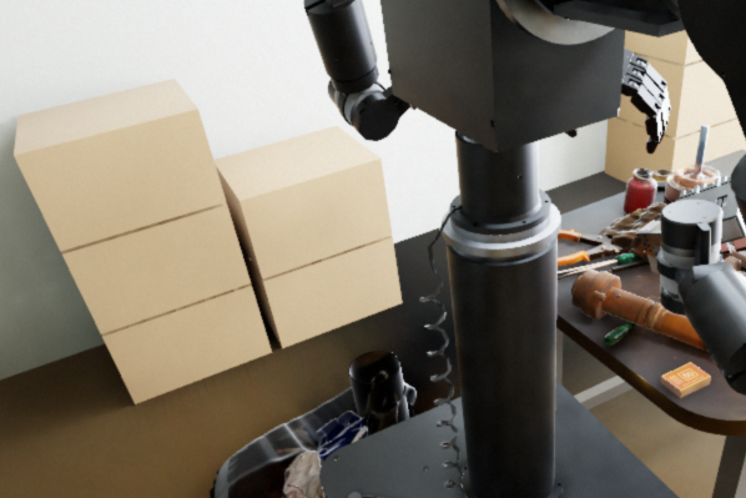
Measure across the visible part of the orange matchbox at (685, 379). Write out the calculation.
Actual size ~ 6.2 cm
Edge pixels: (667, 389), (703, 371)
Size in pixels = sqrt((703 - 667)**2 + (389 - 371)**2) = 40 px
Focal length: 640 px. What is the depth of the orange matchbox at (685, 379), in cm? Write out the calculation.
Depth = focal length * actual size / size in pixels = 640 * 6.2 / 40 = 99.2 cm
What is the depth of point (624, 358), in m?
1.038
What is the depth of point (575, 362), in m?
2.141
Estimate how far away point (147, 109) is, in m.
1.930
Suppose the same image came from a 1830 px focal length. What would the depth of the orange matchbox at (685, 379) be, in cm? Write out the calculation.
Depth = focal length * actual size / size in pixels = 1830 * 6.2 / 40 = 283.6 cm
